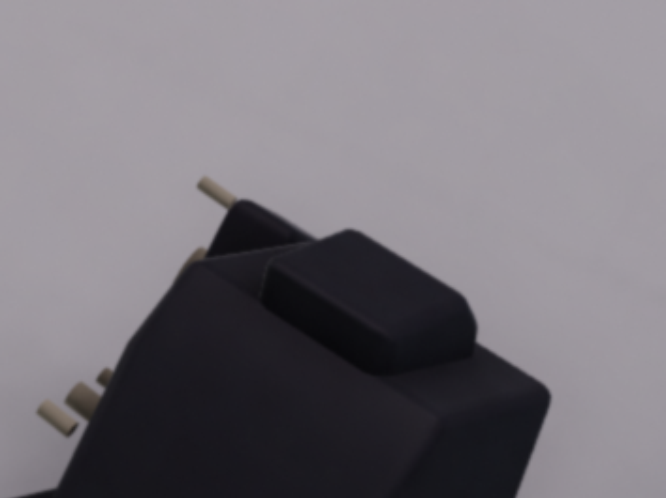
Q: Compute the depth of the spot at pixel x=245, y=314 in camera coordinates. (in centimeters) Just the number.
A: 48.2
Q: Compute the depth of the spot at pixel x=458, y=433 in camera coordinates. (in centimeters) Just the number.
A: 47.9
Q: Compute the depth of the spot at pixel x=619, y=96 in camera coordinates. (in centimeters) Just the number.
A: 60.3
